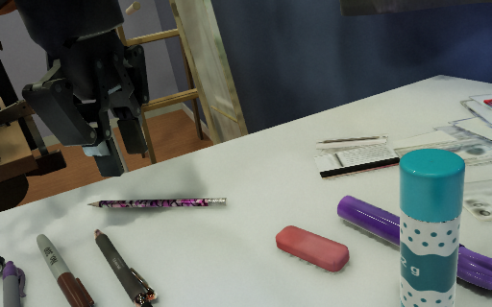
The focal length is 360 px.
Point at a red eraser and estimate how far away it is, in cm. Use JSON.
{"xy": [317, 254], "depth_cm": 25.6}
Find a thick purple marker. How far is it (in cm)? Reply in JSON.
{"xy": [365, 211], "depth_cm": 27.7}
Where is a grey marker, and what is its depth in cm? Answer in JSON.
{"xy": [57, 269], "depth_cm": 29.3}
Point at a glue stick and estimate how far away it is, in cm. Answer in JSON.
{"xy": [425, 259], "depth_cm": 17.4}
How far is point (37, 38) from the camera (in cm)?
27.9
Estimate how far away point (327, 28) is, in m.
0.871
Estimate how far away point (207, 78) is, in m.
1.280
